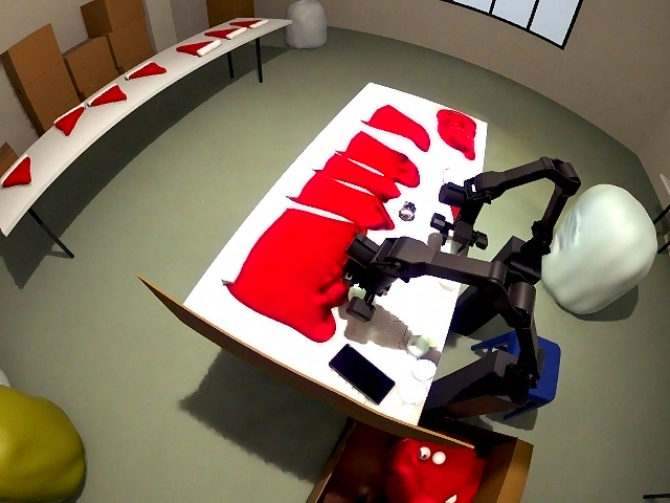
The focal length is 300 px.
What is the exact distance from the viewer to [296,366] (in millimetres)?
709

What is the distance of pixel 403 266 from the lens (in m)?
0.558

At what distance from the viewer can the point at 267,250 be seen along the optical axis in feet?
2.801

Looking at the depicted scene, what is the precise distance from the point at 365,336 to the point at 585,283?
145.1cm

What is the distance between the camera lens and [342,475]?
1050 mm

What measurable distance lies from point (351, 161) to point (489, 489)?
4.731 ft

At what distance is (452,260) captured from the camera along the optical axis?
51.9 cm

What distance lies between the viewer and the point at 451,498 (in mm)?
816

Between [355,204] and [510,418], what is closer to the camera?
[355,204]

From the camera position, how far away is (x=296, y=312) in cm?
76.3

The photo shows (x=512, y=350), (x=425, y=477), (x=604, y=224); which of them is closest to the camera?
(x=425, y=477)

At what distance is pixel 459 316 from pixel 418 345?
72.4cm

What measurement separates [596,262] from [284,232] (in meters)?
1.600

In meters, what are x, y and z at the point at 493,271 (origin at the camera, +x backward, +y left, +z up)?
(-0.469, -0.274, -0.035)

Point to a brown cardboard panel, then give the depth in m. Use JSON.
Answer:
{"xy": [325, 387], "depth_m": 0.474}

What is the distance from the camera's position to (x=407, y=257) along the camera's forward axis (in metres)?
0.548

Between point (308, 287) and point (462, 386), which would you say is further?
point (462, 386)

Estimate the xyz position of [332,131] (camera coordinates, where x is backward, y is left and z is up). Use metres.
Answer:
(-1.241, 0.011, 0.523)
